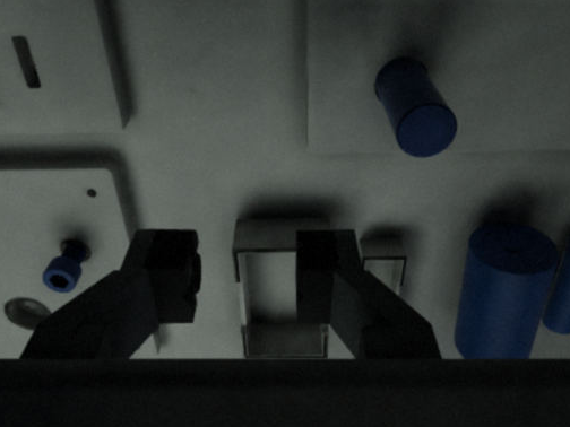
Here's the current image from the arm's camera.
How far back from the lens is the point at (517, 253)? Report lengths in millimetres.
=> 192 millimetres
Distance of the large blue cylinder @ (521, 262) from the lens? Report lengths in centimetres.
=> 18.8 centimetres
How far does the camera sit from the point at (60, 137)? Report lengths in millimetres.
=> 187 millimetres
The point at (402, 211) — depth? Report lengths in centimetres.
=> 20.6 centimetres
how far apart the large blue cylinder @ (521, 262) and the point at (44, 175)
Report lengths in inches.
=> 7.2 inches
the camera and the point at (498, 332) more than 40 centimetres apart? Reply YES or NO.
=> NO
